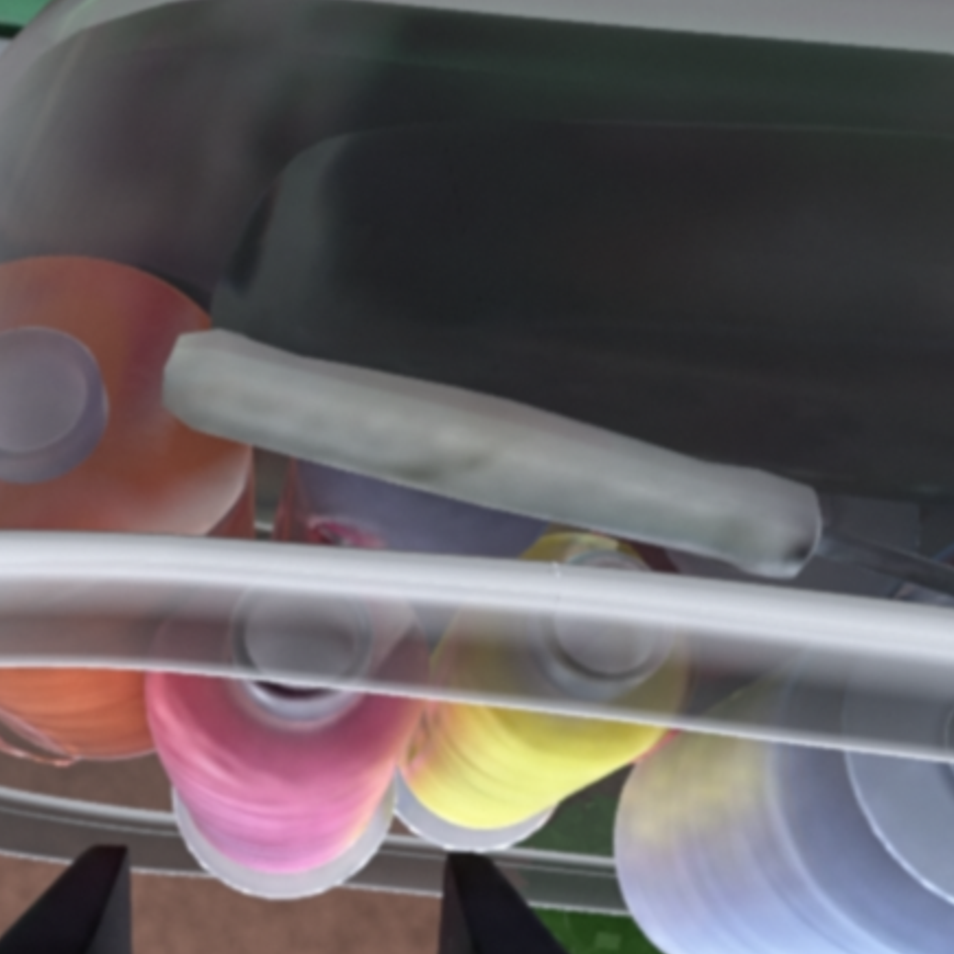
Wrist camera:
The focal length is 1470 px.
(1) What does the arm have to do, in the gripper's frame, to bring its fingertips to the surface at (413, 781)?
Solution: right: 1.2 centimeters, down: 1.8 centimeters, forward: 3.9 centimeters
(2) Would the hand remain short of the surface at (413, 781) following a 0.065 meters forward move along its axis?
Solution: no
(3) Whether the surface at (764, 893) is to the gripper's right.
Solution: yes
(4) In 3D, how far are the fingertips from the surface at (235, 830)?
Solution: roughly 1.2 centimeters
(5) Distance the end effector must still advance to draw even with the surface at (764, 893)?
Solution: roughly 0.5 centimeters
